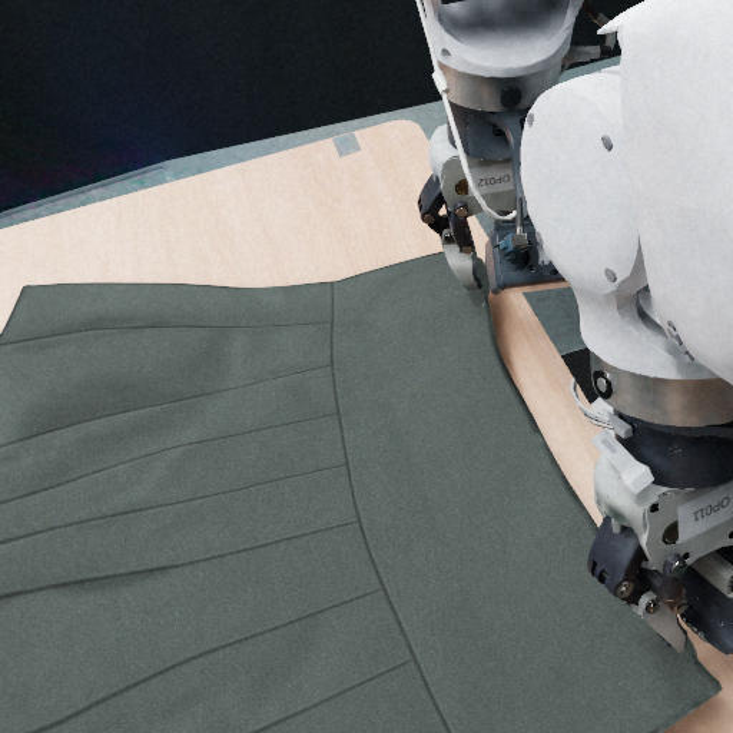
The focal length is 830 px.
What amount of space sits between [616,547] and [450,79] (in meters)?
0.276

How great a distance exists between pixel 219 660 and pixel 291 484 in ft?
0.403

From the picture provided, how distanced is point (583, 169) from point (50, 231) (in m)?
0.648

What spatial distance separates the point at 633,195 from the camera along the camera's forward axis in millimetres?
233

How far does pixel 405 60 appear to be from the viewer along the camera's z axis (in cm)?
181.2

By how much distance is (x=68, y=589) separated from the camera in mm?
531

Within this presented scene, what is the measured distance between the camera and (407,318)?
24.83 inches

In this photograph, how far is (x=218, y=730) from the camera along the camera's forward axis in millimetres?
459

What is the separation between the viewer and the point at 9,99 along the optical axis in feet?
5.568

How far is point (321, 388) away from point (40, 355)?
0.792ft

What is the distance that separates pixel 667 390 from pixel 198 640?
0.320m

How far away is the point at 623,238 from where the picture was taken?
271mm

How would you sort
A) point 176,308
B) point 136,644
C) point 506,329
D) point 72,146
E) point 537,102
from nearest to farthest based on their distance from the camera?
point 537,102 → point 136,644 → point 506,329 → point 176,308 → point 72,146

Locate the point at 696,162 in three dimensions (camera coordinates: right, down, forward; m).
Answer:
(0.072, -0.045, 0.182)

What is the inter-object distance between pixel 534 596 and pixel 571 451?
0.121 meters

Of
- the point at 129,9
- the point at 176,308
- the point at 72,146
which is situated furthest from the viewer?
the point at 72,146

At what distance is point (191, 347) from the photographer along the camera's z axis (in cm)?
66.0

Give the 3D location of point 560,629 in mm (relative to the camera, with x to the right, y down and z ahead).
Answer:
(106, 144, 455)

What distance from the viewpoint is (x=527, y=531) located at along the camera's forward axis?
0.492m

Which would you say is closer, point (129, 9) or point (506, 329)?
point (506, 329)

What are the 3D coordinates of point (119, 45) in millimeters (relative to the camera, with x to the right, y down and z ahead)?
(-503, -654, 1696)

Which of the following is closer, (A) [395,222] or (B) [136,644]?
(B) [136,644]
